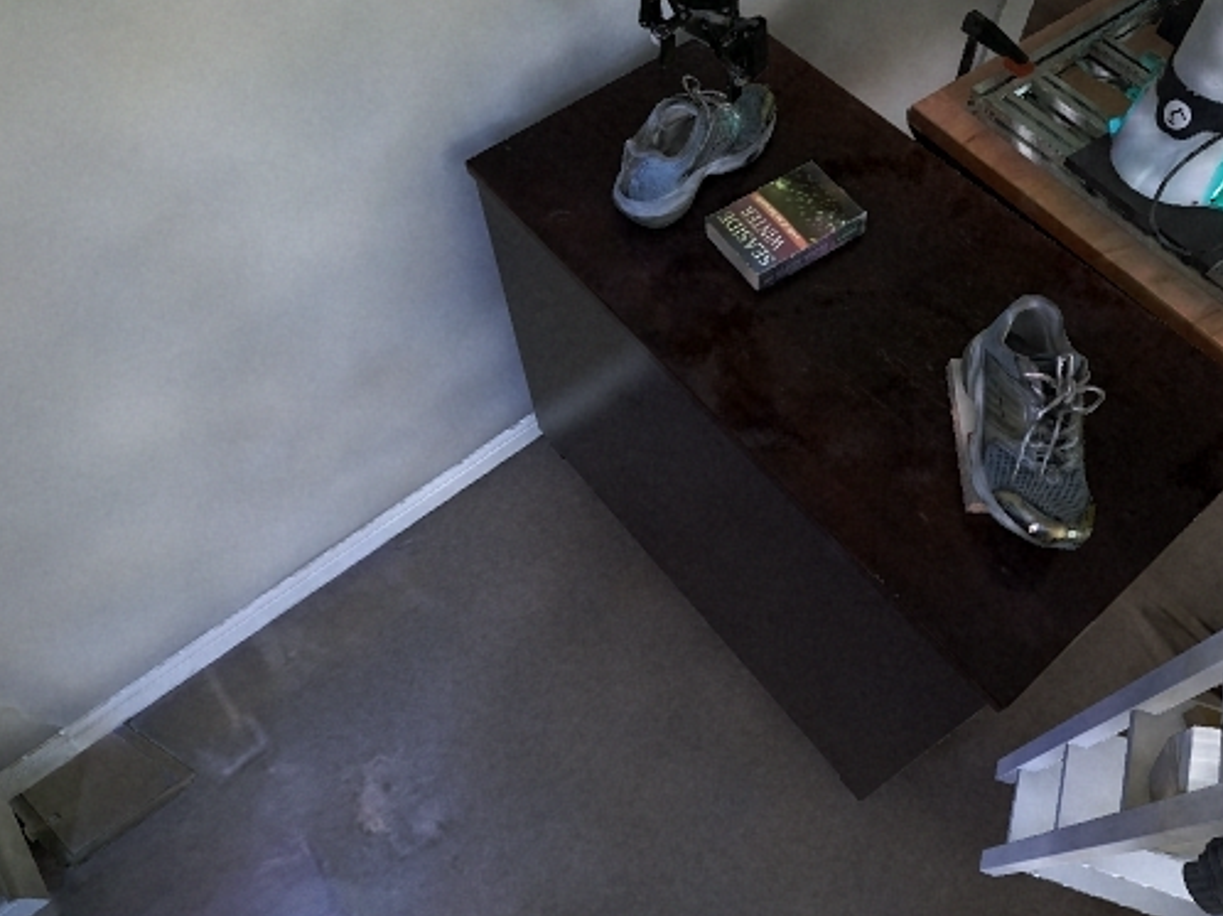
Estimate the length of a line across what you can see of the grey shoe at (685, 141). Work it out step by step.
Actual span ≈ 12.1 cm
Endpoints: (653, 111), (721, 174)
Span in pixels = √((721 - 653)² + (174 - 111)²) = 93 px
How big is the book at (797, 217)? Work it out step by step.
Actual span ≈ 17.0 cm
Endpoints: (727, 258), (843, 191)
Span in pixels = √((843 - 727)² + (258 - 191)²) = 134 px
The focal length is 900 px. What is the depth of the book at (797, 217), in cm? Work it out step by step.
Distance from the camera = focal length · actual span / span in pixels = 900 · 17.0 / 134 = 114.2 cm
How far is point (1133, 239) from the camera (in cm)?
112.8
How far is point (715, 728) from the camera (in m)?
1.576
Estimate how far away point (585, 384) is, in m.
1.333
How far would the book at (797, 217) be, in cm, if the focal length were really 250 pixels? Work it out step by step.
Distance from the camera = focal length · actual span / span in pixels = 250 · 17.0 / 134 = 31.7 cm
